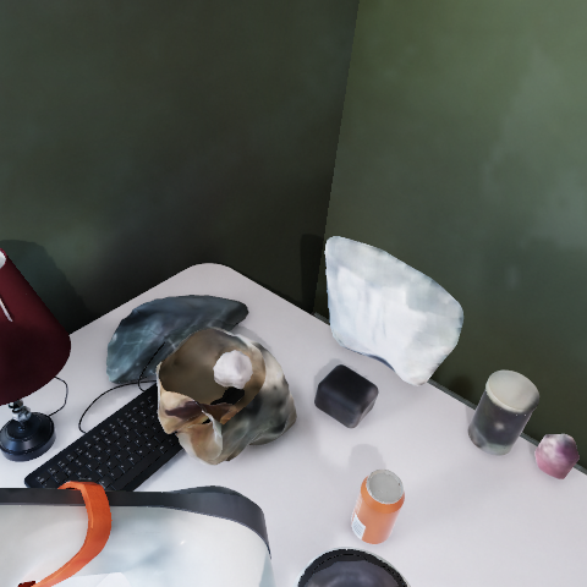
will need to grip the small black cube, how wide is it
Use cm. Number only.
10.5
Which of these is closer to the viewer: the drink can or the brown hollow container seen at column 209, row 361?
drink can
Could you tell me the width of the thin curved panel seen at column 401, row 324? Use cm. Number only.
28.1
